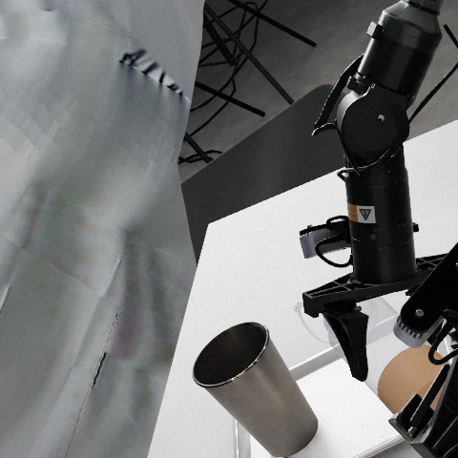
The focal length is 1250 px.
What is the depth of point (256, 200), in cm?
286.3
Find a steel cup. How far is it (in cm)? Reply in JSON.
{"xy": [277, 425], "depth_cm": 123.1}
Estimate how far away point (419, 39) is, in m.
1.066
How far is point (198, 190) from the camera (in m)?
3.054
